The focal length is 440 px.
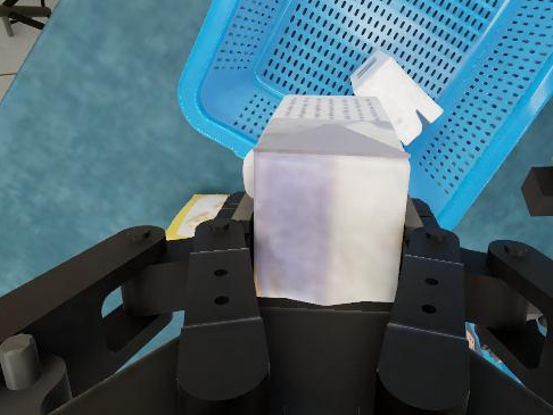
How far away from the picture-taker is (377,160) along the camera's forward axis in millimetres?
108

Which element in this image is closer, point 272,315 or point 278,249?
point 272,315

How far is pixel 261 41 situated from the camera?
1.398 feet

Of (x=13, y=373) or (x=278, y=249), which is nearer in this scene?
(x=13, y=373)

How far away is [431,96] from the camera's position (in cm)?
44.1

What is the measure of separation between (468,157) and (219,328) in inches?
14.33

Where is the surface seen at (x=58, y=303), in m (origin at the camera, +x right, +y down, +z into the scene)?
(-0.040, 0.017, 0.088)

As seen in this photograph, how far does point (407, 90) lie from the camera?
0.34 metres

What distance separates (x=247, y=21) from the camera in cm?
37.4

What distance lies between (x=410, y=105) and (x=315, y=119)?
0.23 m

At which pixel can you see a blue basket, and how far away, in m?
[221,101], 0.401 m

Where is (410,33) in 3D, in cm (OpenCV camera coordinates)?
(13.3, -17.3, 41.9)

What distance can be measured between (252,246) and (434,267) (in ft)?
0.18

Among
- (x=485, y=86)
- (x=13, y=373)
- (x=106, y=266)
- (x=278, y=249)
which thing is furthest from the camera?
(x=485, y=86)

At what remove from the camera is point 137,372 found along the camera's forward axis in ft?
0.24

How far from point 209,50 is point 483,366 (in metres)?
0.33

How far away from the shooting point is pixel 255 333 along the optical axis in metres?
0.07

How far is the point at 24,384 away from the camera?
7.9cm
